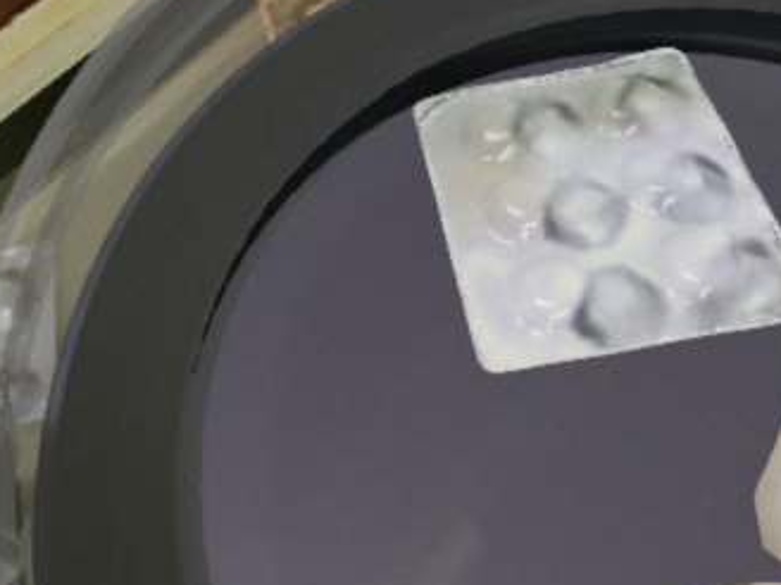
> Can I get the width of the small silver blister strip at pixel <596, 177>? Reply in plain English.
About 5.8cm across.
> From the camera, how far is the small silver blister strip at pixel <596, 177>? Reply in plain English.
Around 14.2cm.
